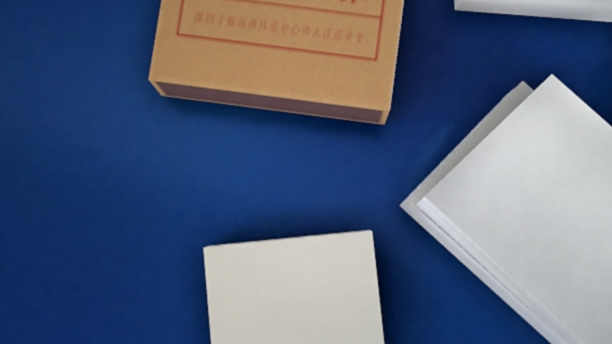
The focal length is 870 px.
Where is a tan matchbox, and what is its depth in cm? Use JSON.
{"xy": [232, 10], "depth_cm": 17.9}
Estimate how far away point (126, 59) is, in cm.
19.4
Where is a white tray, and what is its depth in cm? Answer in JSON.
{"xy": [532, 319], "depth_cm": 17.7}
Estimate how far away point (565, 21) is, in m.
0.193
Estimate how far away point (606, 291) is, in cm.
15.8
